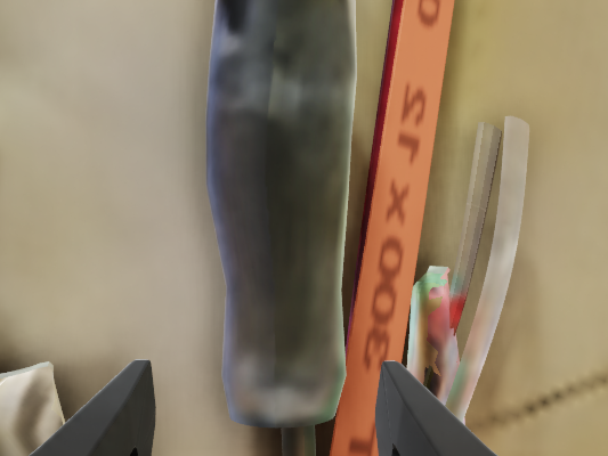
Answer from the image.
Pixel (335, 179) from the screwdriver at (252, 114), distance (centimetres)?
The real-world distance between pixel (335, 179) and the screwdriver at (252, 114) is approximately 2.2 centimeters.

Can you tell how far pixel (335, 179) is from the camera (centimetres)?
The depth of pixel (335, 179) is 12.8 centimeters.

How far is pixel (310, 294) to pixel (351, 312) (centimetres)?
Taking depth into account, pixel (310, 294) and pixel (351, 312) are 3.3 centimeters apart.

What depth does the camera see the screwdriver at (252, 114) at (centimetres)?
The screwdriver at (252, 114) lies at roughly 12.0 centimeters from the camera.

